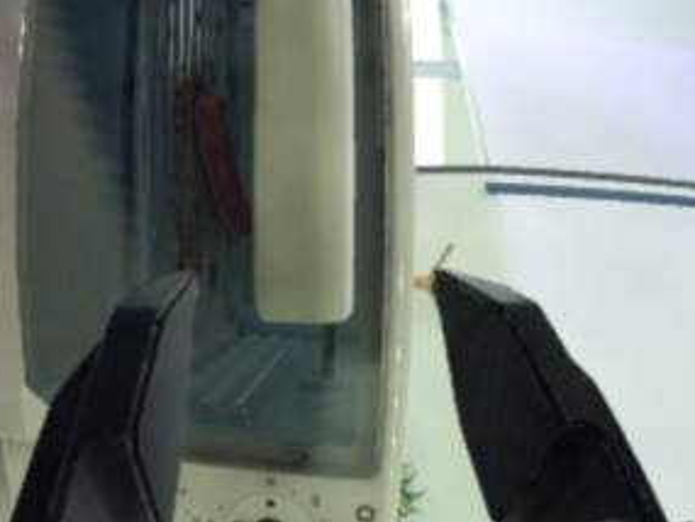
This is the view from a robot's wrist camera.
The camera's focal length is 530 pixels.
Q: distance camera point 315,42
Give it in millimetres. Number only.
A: 119
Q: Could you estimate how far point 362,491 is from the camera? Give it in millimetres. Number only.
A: 165
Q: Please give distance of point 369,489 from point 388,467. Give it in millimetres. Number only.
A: 10
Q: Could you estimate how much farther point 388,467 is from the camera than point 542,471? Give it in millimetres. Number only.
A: 97
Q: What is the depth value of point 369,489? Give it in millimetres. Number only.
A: 165
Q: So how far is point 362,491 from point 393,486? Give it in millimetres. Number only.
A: 11
